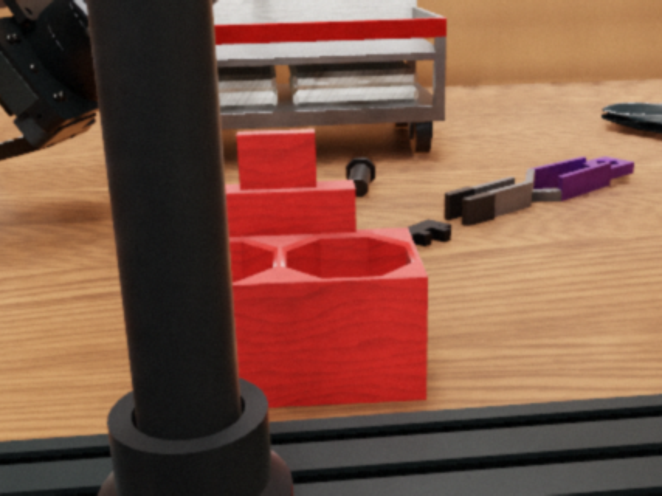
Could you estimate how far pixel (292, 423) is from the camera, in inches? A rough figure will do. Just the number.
10
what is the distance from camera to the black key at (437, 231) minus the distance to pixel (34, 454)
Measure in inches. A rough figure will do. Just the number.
9
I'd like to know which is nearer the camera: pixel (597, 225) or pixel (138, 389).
pixel (138, 389)
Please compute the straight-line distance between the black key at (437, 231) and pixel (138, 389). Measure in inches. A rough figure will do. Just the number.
12
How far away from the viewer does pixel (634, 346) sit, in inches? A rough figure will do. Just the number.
14
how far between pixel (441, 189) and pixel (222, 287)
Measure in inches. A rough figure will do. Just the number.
16
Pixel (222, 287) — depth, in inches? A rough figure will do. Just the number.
7
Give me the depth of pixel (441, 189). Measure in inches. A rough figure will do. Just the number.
23
